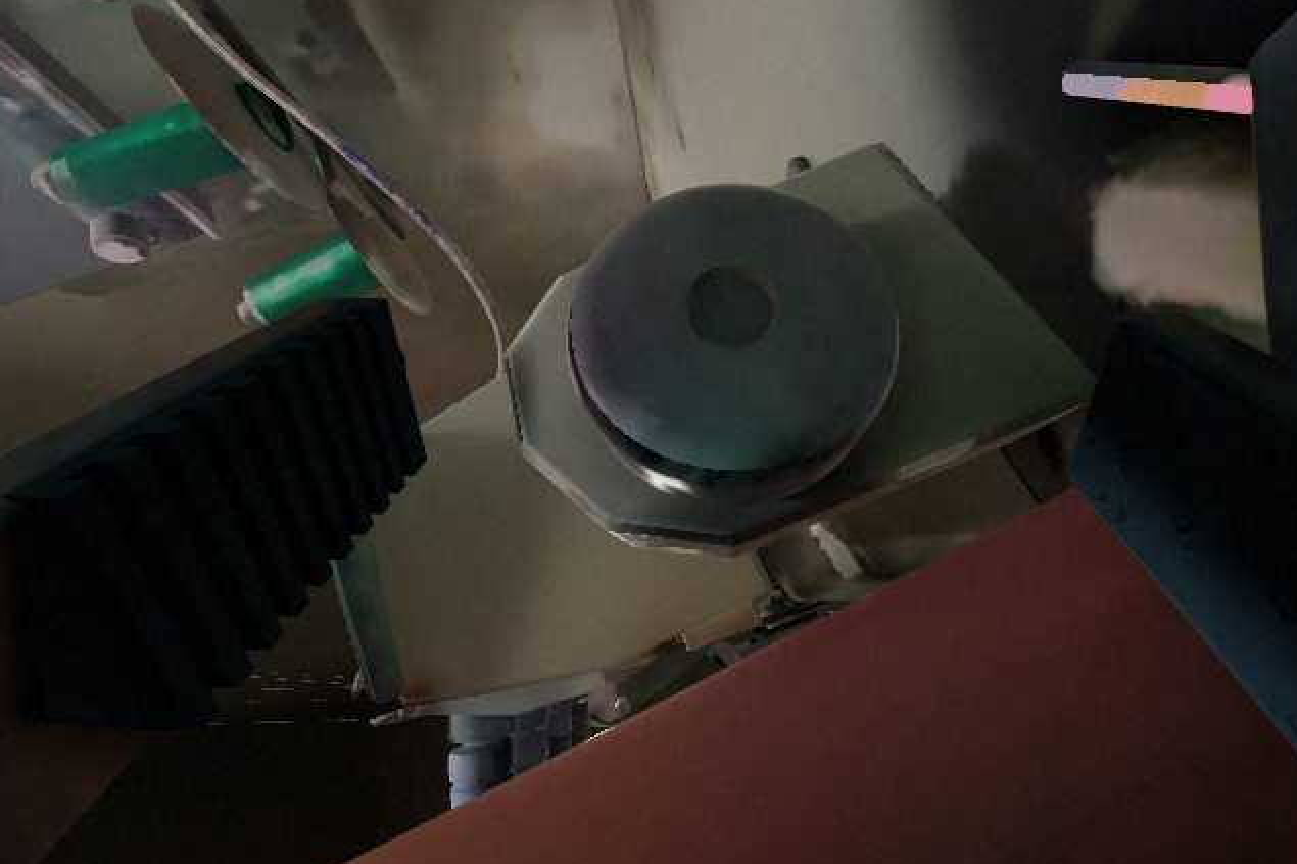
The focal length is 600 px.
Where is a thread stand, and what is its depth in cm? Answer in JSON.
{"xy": [186, 52], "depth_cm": 30.3}
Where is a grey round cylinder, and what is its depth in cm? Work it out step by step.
Position in the image: (777, 309)
Edge pixels: (616, 455), (847, 224)
Span in the image = √((847 - 616)² + (455 - 224)²) = 327 px
Actual span ≈ 7.3 cm
Depth = focal length · actual span / span in the image = 600 · 7.3 / 327 = 13.4 cm
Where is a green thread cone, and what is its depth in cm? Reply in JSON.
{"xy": [74, 170], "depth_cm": 32.3}
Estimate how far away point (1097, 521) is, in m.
0.113
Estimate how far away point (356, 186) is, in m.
0.419
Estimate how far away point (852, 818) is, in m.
0.084
